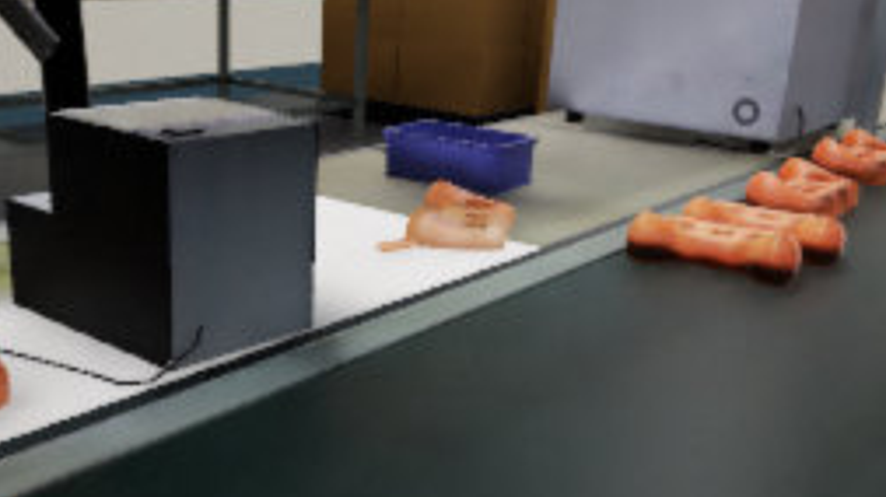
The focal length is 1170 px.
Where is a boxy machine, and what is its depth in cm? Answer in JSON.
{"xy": [229, 197], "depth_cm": 71.5}
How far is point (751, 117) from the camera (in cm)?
147.9
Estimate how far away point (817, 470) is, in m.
0.638
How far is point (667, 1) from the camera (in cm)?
150.6
